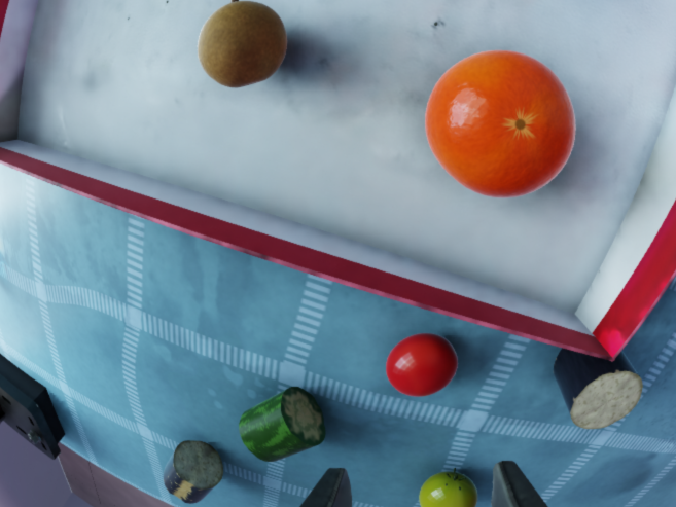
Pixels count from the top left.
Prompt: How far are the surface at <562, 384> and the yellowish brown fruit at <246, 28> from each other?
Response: around 17.1 cm

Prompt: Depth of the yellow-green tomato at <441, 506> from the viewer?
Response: around 15.2 cm

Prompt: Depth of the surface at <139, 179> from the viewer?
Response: around 13.7 cm

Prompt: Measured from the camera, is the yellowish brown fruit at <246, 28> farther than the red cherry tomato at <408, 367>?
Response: nope

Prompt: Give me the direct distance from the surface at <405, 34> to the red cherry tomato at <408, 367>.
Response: around 11.7 cm

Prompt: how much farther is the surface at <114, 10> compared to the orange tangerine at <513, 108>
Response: around 4.2 cm

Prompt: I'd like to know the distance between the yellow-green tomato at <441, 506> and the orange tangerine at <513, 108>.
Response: around 18.3 cm

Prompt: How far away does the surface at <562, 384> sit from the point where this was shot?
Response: around 12.5 cm

